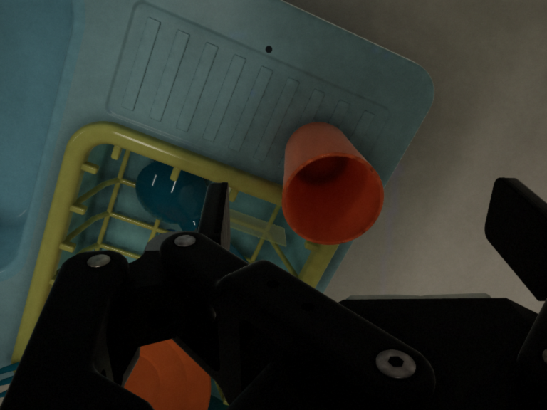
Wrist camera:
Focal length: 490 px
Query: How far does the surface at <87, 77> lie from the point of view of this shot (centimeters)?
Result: 22.7 cm
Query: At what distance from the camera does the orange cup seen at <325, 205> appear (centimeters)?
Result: 23.0 cm
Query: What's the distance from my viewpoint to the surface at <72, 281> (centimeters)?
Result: 10.0 cm
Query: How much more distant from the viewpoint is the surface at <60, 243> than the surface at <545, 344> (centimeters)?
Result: 18.2 cm
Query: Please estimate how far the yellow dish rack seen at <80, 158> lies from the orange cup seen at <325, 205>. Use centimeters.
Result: 12.0 cm
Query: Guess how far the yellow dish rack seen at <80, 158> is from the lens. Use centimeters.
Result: 23.7 cm
